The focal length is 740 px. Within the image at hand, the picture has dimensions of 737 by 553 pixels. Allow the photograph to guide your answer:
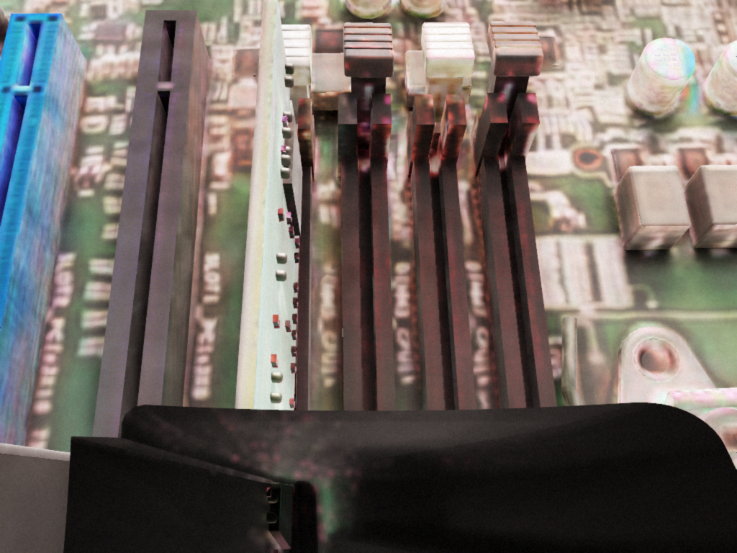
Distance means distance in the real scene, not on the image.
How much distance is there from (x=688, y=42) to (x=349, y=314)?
76 millimetres

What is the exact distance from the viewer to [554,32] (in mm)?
125

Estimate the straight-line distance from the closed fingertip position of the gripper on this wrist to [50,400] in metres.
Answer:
0.039

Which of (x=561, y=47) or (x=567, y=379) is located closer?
(x=567, y=379)

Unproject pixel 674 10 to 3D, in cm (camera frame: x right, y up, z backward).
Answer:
(5.2, 4.5, -12.7)

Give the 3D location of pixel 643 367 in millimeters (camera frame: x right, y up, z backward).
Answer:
(37, -12, -100)

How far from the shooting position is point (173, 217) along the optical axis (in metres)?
0.097

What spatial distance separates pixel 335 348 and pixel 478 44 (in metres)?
0.058

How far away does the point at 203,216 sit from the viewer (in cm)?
10.9

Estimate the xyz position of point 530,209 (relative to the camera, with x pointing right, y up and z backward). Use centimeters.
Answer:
(2.3, 0.9, -10.4)

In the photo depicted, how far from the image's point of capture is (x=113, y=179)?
0.366 ft

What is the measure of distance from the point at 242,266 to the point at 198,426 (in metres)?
0.087

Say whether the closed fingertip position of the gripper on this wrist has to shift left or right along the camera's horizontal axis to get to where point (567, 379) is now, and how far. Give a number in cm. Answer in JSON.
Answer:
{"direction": "right", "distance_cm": 3.5}

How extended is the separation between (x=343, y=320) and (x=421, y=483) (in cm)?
6.4

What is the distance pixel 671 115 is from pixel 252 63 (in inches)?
2.65

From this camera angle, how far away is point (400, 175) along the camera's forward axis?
0.113 m

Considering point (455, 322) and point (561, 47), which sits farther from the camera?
point (561, 47)

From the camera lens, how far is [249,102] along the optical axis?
0.118m

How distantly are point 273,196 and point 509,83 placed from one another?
4.7 centimetres

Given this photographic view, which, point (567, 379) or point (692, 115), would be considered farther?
point (692, 115)

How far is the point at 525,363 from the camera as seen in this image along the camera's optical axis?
0.098 meters

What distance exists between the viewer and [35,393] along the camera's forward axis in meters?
0.098

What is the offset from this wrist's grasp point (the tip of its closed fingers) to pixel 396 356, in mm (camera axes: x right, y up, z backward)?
(13, 15, -22)

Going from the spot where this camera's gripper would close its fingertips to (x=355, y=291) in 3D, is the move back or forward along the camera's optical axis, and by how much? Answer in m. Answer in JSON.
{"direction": "forward", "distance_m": 0.019}

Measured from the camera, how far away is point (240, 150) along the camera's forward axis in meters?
0.114
